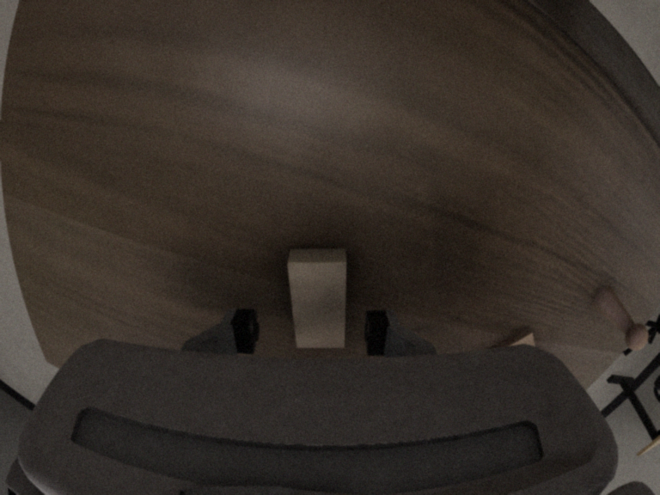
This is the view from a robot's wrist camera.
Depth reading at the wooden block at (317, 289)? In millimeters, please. 154 mm.
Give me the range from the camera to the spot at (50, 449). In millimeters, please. 49 mm.
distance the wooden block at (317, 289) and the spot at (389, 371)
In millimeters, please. 67 mm.
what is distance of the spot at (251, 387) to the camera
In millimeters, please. 89 mm.
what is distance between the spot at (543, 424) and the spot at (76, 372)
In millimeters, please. 162 mm.
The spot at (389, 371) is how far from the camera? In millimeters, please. 96 mm.
